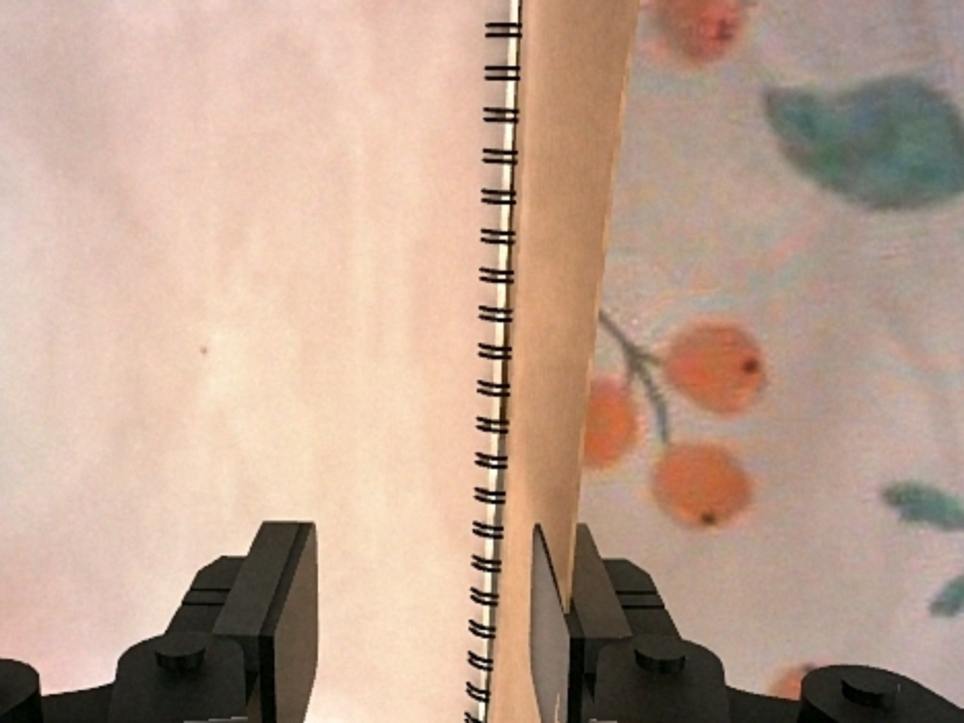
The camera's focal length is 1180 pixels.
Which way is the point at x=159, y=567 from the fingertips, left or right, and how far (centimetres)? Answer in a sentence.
Centering the tool tip on the point at x=159, y=567 calls for a sideways translation of 7.0 centimetres to the left.
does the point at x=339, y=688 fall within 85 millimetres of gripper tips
No.
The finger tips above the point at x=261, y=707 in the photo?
Yes.
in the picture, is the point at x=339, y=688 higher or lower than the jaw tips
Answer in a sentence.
In the picture, the point at x=339, y=688 appears lower than the jaw tips.
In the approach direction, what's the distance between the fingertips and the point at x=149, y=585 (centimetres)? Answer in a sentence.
Looking down the gripper's axis, the fingertips are behind the point at x=149, y=585 by 14.3 centimetres.
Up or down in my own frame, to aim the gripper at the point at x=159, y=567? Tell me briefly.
You'd move down.
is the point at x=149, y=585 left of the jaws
Yes.
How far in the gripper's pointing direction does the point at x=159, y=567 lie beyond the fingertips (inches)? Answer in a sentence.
Counting only the direction the gripper points, the point at x=159, y=567 is ahead of the jaw tips by 5.6 inches.
